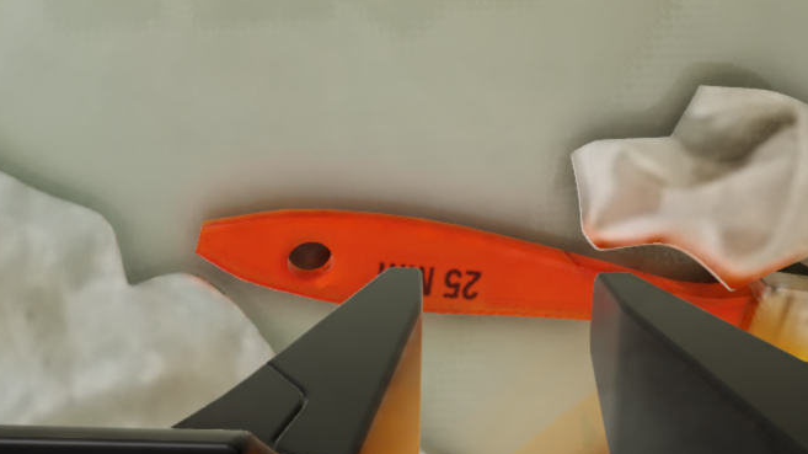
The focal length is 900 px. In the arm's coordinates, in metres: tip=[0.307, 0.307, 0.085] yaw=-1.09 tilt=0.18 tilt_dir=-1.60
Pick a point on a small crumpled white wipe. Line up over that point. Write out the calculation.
Small crumpled white wipe: pixel (776, 193)
Where the gripper would land: (409, 93)
Gap right in the picture: about 0.068 m
Gap up in the picture: about -0.014 m
Picture right, in the arm's axes = (cos(yaw), sin(yaw)) = (cos(-1.09), sin(-1.09)) = (0.462, -0.887)
Picture up, in the arm's axes = (-sin(yaw), cos(yaw)) = (0.887, 0.462)
Move = gap right * picture right + gap up * picture up = 0.068 * (0.462, -0.887) + (-0.014) * (0.887, 0.462) = (0.019, -0.067) m
Goal = tip + move = (0.307, 0.307) + (0.019, -0.067) = (0.326, 0.240) m
Distance to move = sqrt(0.019^2 + (-0.067)^2) = 0.070 m
Lined up already (within 0.02 m)? 0.070 >= 0.02, so no
